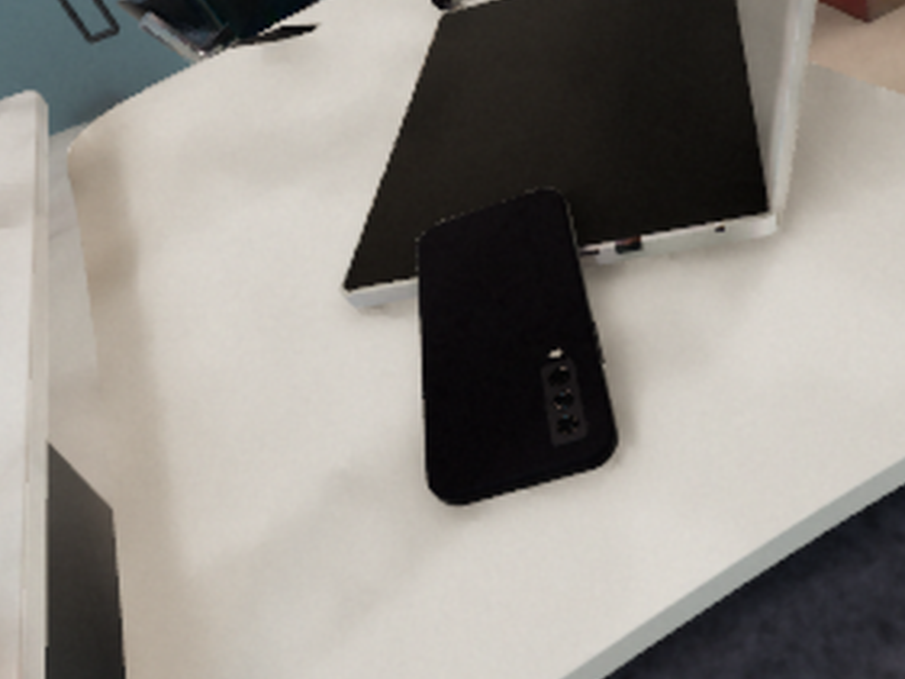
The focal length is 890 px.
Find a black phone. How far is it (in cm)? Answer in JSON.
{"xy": [475, 278], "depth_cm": 42.7}
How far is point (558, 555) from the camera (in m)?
0.332
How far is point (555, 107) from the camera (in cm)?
54.0
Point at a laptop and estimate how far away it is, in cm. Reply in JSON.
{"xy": [510, 82], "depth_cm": 58.4}
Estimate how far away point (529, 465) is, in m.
0.350
